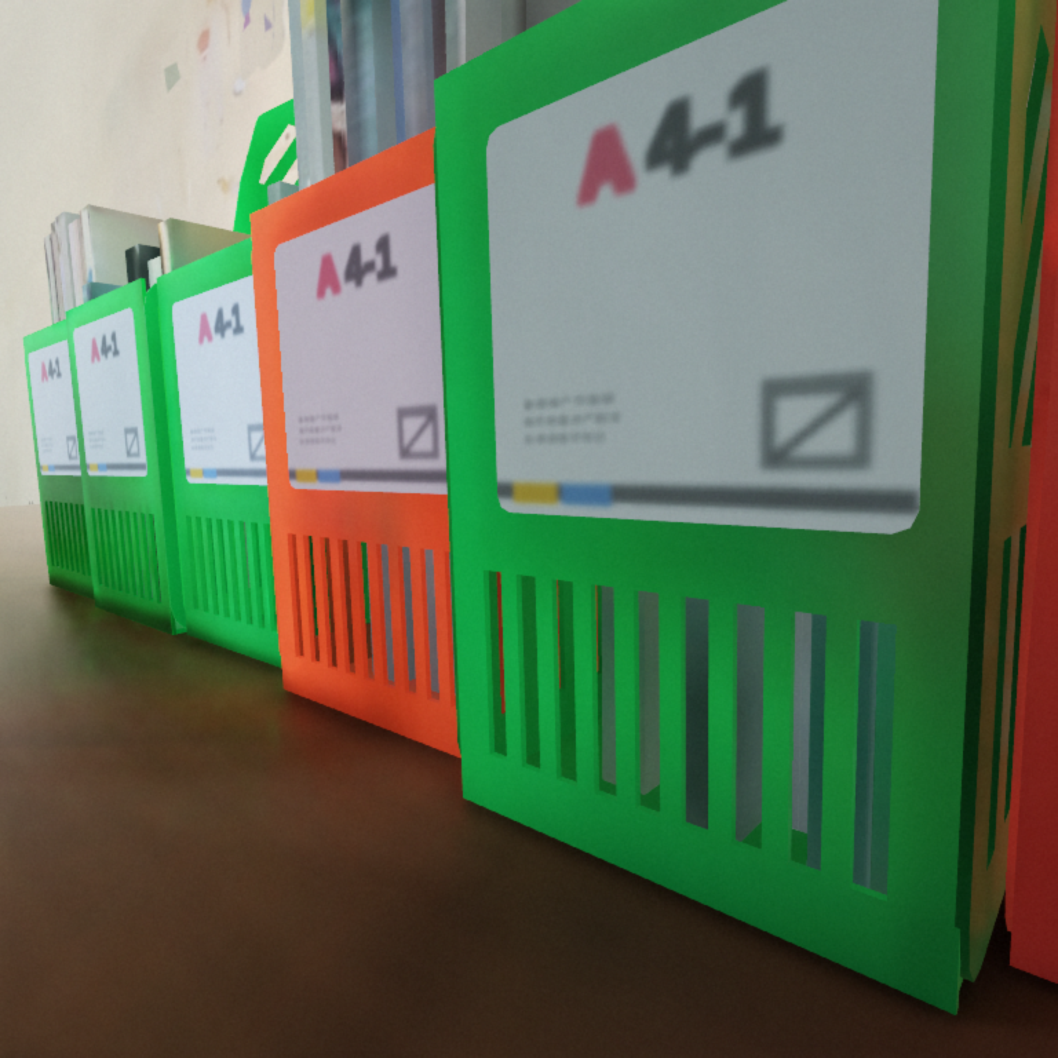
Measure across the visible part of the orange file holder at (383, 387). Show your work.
Real span ≈ 14.5 cm
Opposite edges: (342, 170), (365, 720)
Span in the image = √((365 − 342)² + (720 − 170)²) = 550 px
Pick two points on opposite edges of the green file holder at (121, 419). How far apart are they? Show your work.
Real span ≈ 14.5 cm
Opposite edges: (110, 292), (139, 622)
Span in the image = √((139 − 110)² + (622 − 292)²) = 331 px
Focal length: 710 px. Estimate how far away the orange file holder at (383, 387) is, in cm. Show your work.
Distance = focal length × real span / span in the image = 710 × 14.5 / 550 = 18.7 cm
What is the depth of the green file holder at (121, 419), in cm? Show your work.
Distance = focal length × real span / span in the image = 710 × 14.5 / 331 = 31.1 cm
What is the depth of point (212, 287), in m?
0.251
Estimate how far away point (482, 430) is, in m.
0.137
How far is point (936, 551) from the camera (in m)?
0.088
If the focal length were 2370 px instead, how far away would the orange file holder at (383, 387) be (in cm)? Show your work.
Distance = focal length × real span / span in the image = 2370 × 14.5 / 550 = 62.5 cm
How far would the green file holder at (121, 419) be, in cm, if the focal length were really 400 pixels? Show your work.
Distance = focal length × real span / span in the image = 400 × 14.5 / 331 = 17.5 cm
